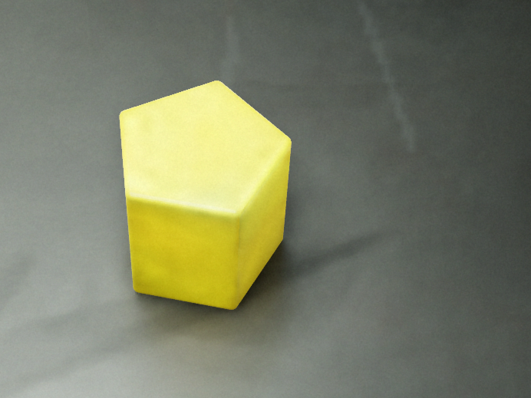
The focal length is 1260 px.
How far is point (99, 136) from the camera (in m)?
0.34
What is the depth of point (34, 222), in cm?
32.5
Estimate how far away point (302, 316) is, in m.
0.31
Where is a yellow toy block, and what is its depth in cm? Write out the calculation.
Pixel: (190, 250)
Edge pixels: (201, 85), (219, 307)
Span in pixels = √((219 - 201)² + (307 - 85)²) = 223 px
True span ≈ 5.4 cm
Distance from the camera = focal length × true span / span in pixels = 1260 × 5.4 / 223 = 30.5 cm
